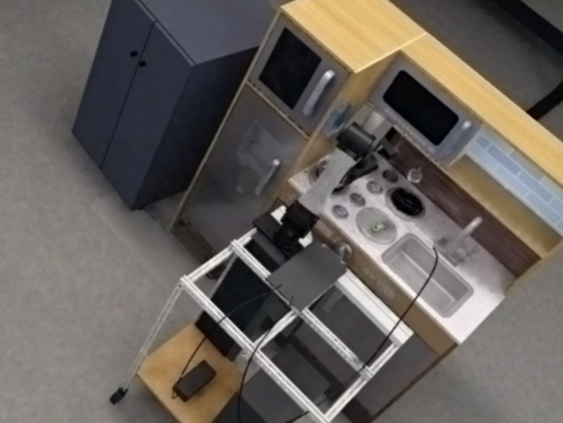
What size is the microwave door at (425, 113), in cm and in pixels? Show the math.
Physical span ~ 31.0 cm
Opposite edges: (382, 77), (465, 146)
Apparent span = sqrt((465 - 382)**2 + (146 - 77)**2) = 108 px
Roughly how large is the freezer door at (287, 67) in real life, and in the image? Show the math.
Physical span ~ 26.1 cm
Opposite edges: (264, 46), (330, 104)
Apparent span = sqrt((330 - 264)**2 + (104 - 46)**2) = 88 px
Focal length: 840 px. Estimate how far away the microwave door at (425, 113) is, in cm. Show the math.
Distance = focal length * physical span / apparent span = 840 * 31.0 / 108 = 241.1 cm
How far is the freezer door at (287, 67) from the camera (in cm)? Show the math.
Distance = focal length * physical span / apparent span = 840 * 26.1 / 88 = 249.1 cm
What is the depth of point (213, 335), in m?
2.628
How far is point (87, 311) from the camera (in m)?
2.796
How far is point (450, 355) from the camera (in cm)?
313.9
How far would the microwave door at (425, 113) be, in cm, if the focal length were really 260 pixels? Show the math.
Distance = focal length * physical span / apparent span = 260 * 31.0 / 108 = 74.6 cm
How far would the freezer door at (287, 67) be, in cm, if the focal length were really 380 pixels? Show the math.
Distance = focal length * physical span / apparent span = 380 * 26.1 / 88 = 112.7 cm
